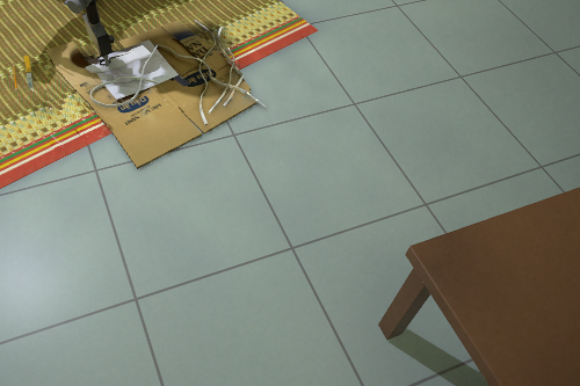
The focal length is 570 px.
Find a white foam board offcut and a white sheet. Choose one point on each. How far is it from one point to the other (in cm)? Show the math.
White foam board offcut: pixel (144, 53), depth ~ 226.2 cm
White sheet: pixel (157, 62), depth ~ 224.7 cm
Gap across the image ~ 6.4 cm
Depth gap = 226.2 - 224.7 = 1.5 cm
Total distance = sqrt(gap across the image**2 + depth gap**2) = sqrt(6.4**2 + 1.5**2) = 6.6 cm
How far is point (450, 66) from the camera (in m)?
2.363
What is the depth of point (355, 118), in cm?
214.1
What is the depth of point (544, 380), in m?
1.126
